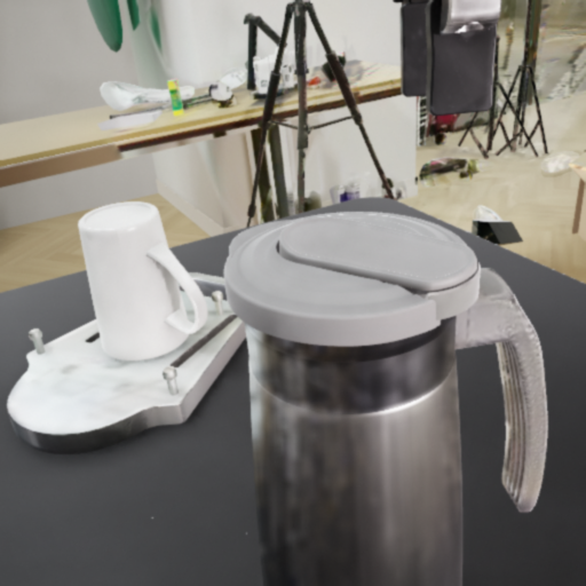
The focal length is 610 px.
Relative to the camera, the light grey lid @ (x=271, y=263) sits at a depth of 0.206 m.
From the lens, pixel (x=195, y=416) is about 0.514 m away.
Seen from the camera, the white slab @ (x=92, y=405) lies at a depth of 0.504 m.
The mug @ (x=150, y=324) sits 0.544 m from the camera.
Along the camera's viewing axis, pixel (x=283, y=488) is 0.226 m out.
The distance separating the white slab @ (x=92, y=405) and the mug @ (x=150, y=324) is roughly 0.086 m.
